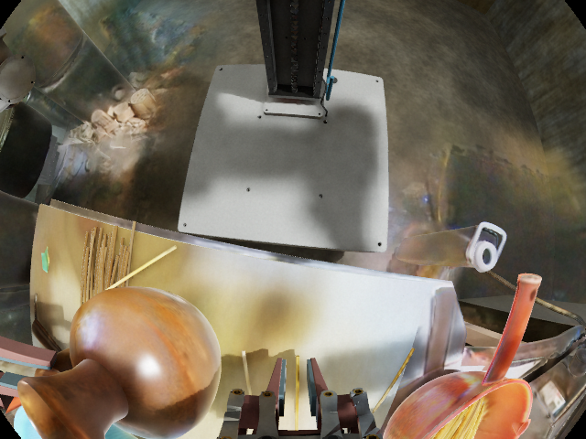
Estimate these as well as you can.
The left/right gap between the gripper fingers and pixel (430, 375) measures 17.3 cm right.
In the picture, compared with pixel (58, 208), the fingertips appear lower.
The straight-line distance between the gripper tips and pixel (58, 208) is 41.7 cm.
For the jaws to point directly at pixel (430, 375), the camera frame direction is down.
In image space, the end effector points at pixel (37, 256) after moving up.
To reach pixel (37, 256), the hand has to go left.
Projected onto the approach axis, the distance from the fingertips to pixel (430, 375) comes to 5.8 cm.
